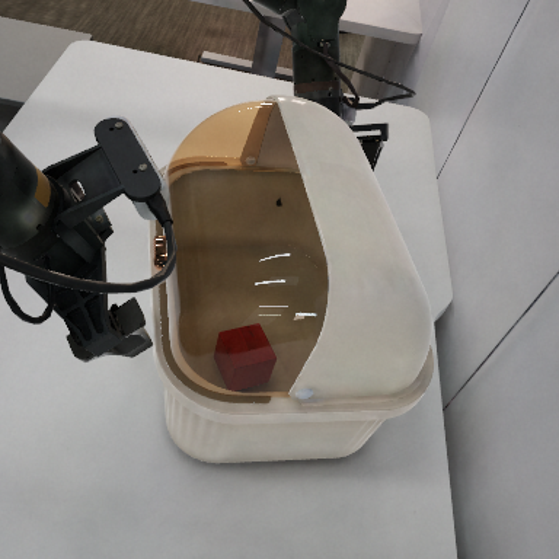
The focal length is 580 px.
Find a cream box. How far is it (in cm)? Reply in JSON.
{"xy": [280, 328], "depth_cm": 43.6}
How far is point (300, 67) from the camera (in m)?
0.688
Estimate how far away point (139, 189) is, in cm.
36.6
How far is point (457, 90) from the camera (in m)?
0.960
